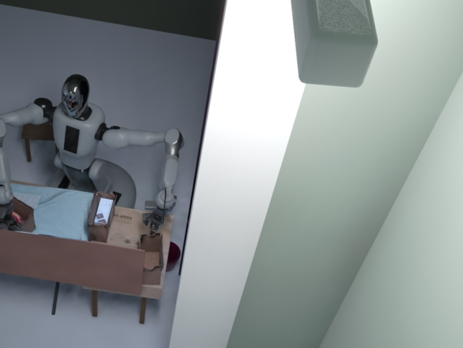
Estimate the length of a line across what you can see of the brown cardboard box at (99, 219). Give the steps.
True span: about 27.3 cm
Opposite edges: (94, 241), (106, 193)
Apparent span = sqrt((106 - 94)^2 + (241 - 193)^2) = 49 px
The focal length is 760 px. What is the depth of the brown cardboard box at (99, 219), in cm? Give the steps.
Depth = focal length * true span / apparent span = 760 * 27.3 / 49 = 423.4 cm
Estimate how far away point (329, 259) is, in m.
3.10
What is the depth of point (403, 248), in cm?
255.6
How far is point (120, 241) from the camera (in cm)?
434.6
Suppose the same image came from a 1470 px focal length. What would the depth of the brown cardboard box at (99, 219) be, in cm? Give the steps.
Depth = focal length * true span / apparent span = 1470 * 27.3 / 49 = 819.0 cm
